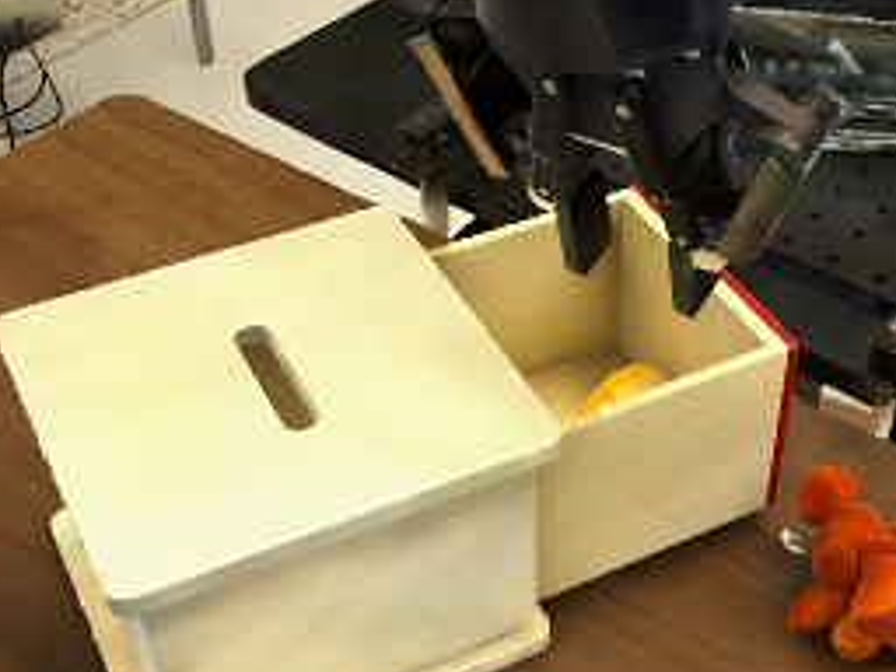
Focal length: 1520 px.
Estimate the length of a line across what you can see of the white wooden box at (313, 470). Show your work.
Real size ≈ 28.2 cm
Opposite edges: (66, 570), (748, 295)
Size in pixels = √((748 - 66)² + (570 - 295)²) = 735 px
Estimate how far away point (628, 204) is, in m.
0.624
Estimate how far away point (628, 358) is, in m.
0.672
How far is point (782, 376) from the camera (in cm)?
56.7
